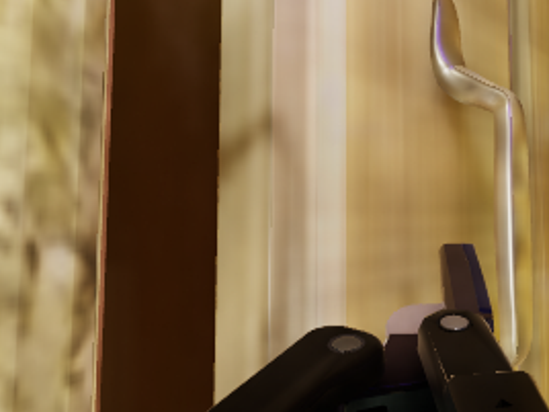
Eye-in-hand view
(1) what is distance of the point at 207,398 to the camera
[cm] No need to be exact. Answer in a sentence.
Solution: The point at 207,398 appears at a camera distance of 31 centimetres.
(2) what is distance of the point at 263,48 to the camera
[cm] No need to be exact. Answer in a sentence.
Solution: The point at 263,48 appears at a camera distance of 14 centimetres.
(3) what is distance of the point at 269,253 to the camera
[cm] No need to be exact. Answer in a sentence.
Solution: The point at 269,253 appears at a camera distance of 14 centimetres.
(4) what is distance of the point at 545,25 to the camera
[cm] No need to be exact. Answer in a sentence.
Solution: The point at 545,25 appears at a camera distance of 28 centimetres.
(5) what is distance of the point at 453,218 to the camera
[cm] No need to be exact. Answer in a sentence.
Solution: The point at 453,218 appears at a camera distance of 20 centimetres.
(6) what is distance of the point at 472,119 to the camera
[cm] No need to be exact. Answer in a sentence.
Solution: The point at 472,119 appears at a camera distance of 21 centimetres.
